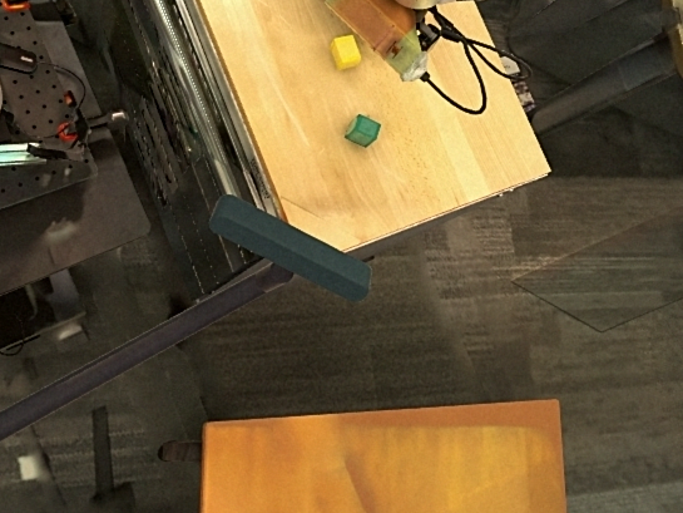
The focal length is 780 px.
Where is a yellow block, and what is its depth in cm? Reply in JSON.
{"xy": [350, 50], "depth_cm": 115.0}
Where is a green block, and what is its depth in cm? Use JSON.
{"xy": [357, 127], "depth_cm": 111.3}
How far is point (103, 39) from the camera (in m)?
1.723
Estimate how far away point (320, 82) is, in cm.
116.0
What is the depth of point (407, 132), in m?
1.182
